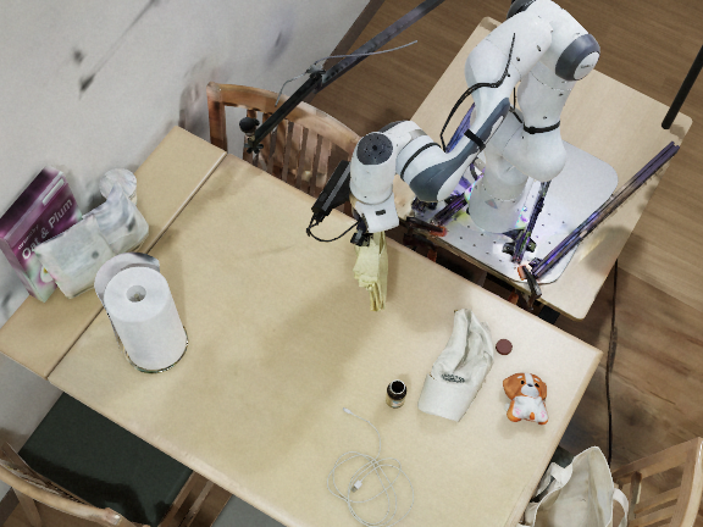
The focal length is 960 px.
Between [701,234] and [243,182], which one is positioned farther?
[701,234]

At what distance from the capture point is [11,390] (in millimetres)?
2589

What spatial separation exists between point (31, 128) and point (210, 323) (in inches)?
24.57

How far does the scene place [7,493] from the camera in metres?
2.849

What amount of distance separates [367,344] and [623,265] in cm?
136.0

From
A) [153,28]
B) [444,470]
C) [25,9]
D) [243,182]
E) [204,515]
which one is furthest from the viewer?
[204,515]

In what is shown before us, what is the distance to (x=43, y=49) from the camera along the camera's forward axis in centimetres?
202.4

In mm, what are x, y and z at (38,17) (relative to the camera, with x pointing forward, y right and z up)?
(1961, -628, 494)

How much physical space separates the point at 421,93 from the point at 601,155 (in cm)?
113.1

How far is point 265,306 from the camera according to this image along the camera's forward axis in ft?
7.925

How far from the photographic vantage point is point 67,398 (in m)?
2.604

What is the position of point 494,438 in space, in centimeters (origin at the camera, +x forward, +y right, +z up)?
(226.9, 34.0, -41.5)

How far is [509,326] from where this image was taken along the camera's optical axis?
2404mm

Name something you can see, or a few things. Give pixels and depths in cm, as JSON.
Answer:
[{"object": "white cap", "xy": [470, 344], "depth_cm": 233.7}, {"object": "purple box", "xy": [15, 228], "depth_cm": 214.0}, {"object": "white paper towel roll", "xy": [127, 300], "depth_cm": 209.6}, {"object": "yellow folded cloth", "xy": [369, 277], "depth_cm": 213.9}]

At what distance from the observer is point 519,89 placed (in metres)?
2.145

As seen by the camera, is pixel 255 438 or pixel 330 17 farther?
pixel 330 17

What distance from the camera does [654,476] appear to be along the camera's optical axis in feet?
9.879

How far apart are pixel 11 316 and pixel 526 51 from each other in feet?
4.590
